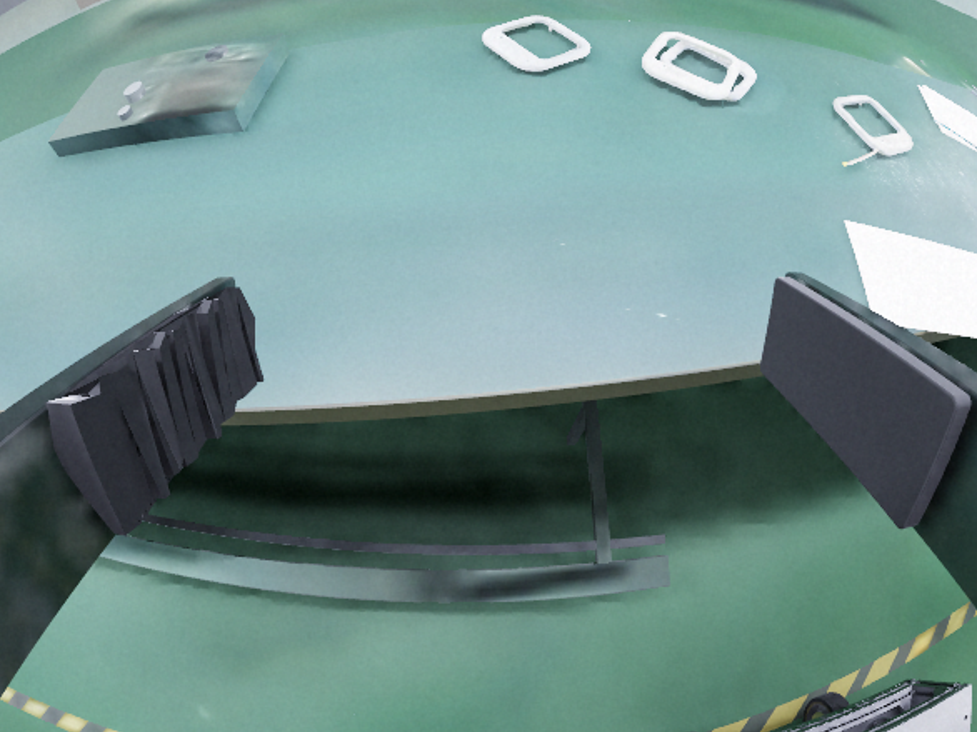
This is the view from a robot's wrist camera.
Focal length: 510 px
Quick check: fingertips to the white card seen at (x=886, y=265), along the approach axis, how far in centimetres? Just the number.
25.5

In the eye-in-hand camera, how far vertically is the point at (x=47, y=345) from the gripper's approach line in centimetres? Just the number. Count down as positive.
+9.9

Is the gap between the fingertips and the point at (x=312, y=391) smaller than 43 centimeters? Write 1 for yes and 0 for no.
1

How far must the jaws travel forward to reach the level of the point at (x=47, y=345) in centimetres? Just the number.
19.3

Is the point at (x=99, y=307) within a radius of 25 centimeters around the gripper fingertips? Write 1 for yes and 0 for no.
0

In image terms, is the white card seen at (x=886, y=265) left of the end effector? Write 1 for yes and 0 for no.
0

Which way should the end effector shift to line up with the point at (x=47, y=345), left or right?
left

